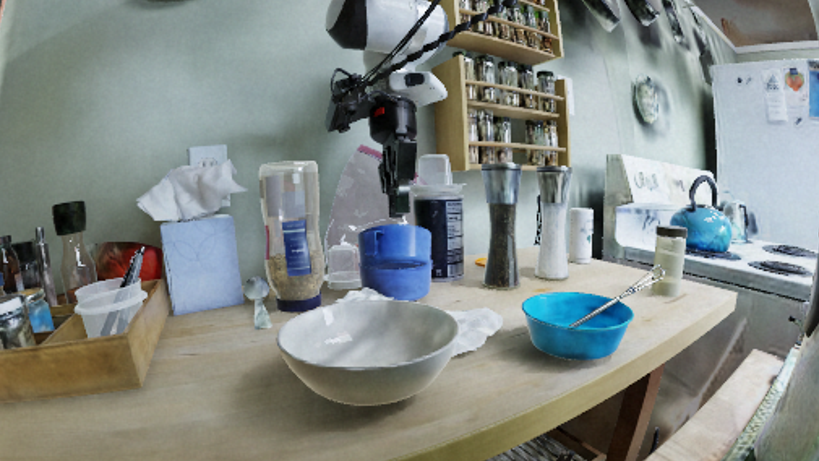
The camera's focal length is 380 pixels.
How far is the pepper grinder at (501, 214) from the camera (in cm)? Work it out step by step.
Actual span ≈ 18.8 cm
Edge pixels: (501, 163), (501, 290)
Span in pixels = 290 - 163 = 127 px
Depth = focal length * actual span / span in pixels = 380 * 18.8 / 127 = 56.3 cm
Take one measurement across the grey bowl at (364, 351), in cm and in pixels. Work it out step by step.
Actual span ≈ 11.9 cm
Edge pixels: (280, 353), (454, 353)
Span in pixels = 454 - 280 = 174 px
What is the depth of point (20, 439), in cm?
18.3
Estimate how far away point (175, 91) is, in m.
0.55
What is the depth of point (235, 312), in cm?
50.9
